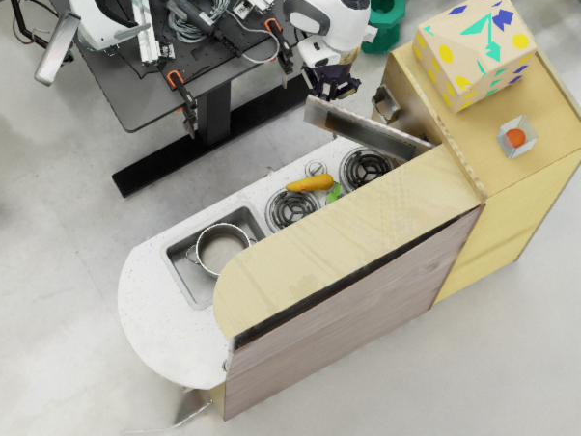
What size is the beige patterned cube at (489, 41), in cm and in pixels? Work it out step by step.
Physical span ~ 23.9 cm
Endpoints: (427, 73), (523, 24)
Apparent span = sqrt((523 - 427)**2 + (73 - 24)**2) = 108 px
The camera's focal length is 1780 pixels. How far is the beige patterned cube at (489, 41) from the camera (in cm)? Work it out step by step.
Depth = focal length * physical span / apparent span = 1780 * 23.9 / 108 = 393.9 cm
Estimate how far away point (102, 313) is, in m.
4.776
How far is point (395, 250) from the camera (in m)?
3.864
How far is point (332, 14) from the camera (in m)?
3.657
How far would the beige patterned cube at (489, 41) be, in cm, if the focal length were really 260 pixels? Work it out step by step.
Depth = focal length * physical span / apparent span = 260 * 23.9 / 108 = 57.5 cm
